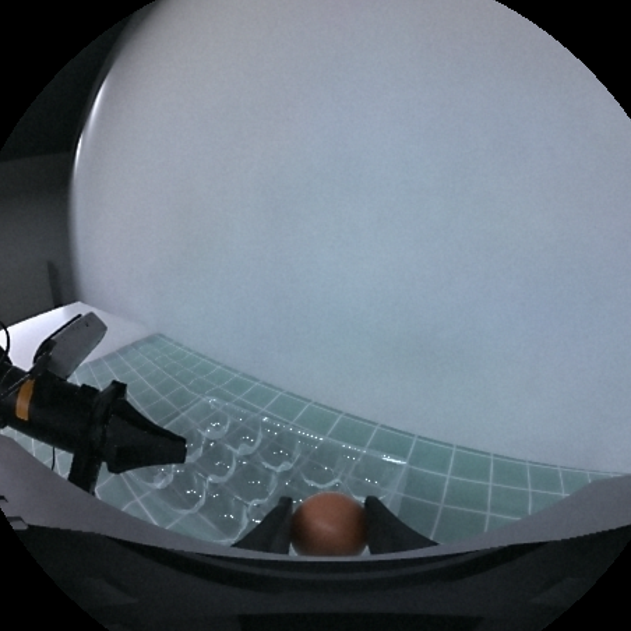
depth of the surface at (346,154)	223 mm
the surface at (391,325) depth value	247 mm
the surface at (486,367) depth value	201 mm
camera distance the surface at (427,412) minus the surface at (564,279)	104 mm
the surface at (391,325) to the surface at (486,367) dist	105 mm
distance camera to the surface at (352,53)	177 mm
